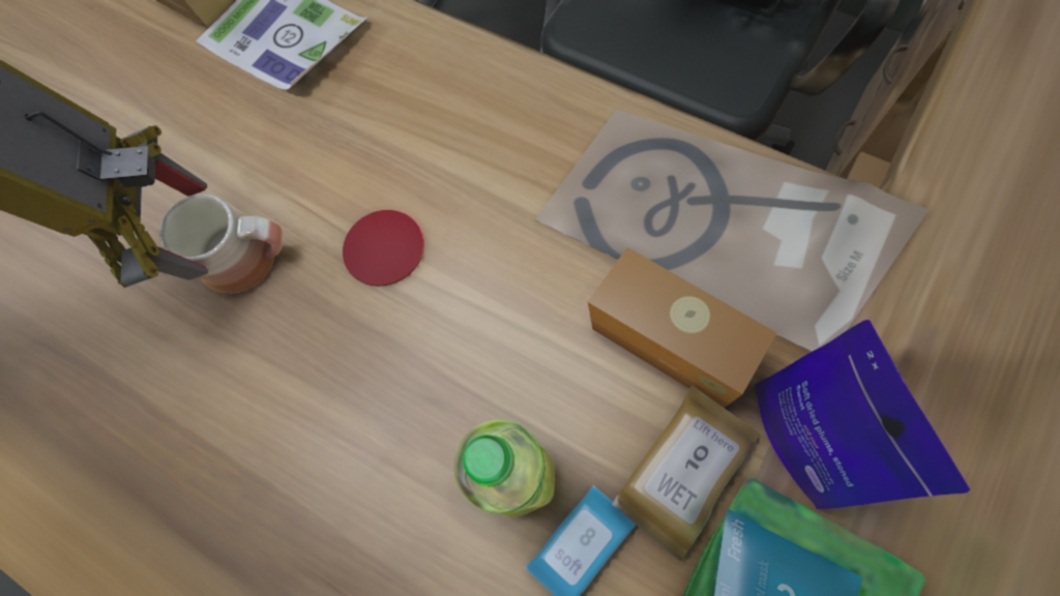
Q: Next: the white printed leaflet at column 253, row 45 or the brown packet at column 695, row 447, which is closer to the camera?
A: the brown packet
Q: For my lab report, what is the width of the brown packet at column 695, row 447?
A: approx. 68 millimetres
Q: Could you tell me how far apart the small orange box at column 700, row 337 and the light blue pack at column 606, row 531 really are?
A: approx. 185 millimetres
Q: Estimate how far from the lens the small orange box at column 700, row 337 is.
A: approx. 514 millimetres
Q: Check the length of the brown packet at column 695, row 447.
A: approx. 130 millimetres
Q: distance from camera to the light blue pack at column 606, row 531?
A: approx. 524 millimetres
Q: What is the maximum extent of the small orange box at column 700, row 337?
A: approx. 147 millimetres
